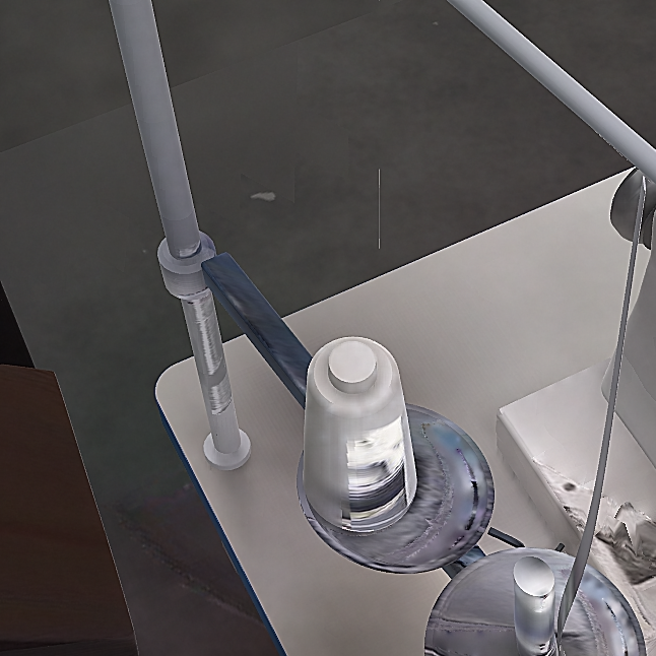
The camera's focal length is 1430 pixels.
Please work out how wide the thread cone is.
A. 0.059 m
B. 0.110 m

A

